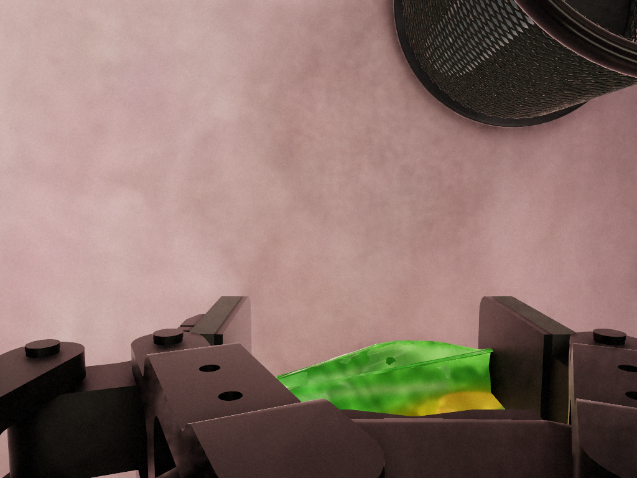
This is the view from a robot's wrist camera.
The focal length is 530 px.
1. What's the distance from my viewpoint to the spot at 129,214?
0.192 meters
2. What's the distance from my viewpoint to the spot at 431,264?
0.195 meters
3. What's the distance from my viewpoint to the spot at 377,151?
0.191 meters
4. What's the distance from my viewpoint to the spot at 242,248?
0.193 meters
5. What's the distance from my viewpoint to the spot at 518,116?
0.181 meters
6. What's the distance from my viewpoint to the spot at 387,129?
0.190 meters
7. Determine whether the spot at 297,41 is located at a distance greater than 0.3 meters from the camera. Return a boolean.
False
